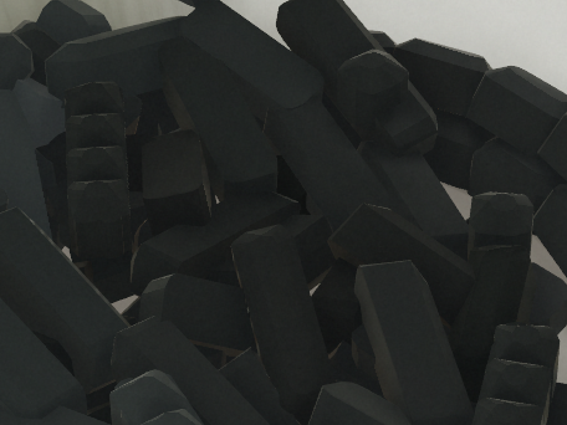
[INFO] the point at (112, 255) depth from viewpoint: 34.2 cm.
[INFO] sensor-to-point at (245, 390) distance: 32.5 cm.
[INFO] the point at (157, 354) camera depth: 32.3 cm.
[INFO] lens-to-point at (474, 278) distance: 33.2 cm.
